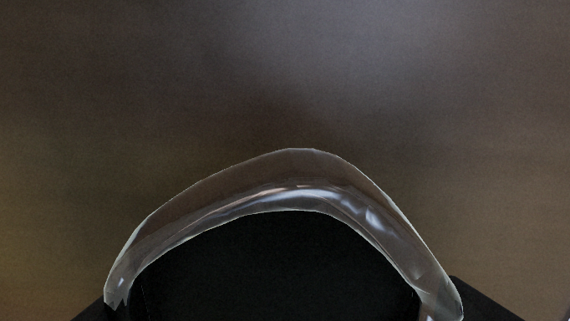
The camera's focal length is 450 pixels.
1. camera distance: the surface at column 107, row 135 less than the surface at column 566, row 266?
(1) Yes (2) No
(1) Yes
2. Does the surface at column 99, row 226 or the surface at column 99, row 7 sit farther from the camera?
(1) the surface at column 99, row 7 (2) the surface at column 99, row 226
(2) the surface at column 99, row 226
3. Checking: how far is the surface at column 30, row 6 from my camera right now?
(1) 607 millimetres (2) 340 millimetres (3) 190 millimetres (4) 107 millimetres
(4) 107 millimetres
